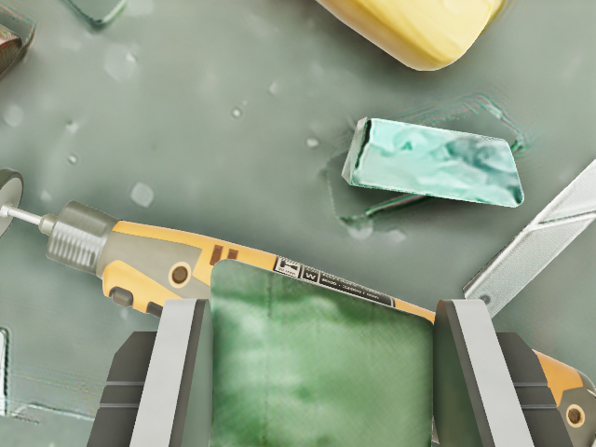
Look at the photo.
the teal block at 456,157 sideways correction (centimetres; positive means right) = 5.2
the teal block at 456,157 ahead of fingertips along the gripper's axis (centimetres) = 12.8
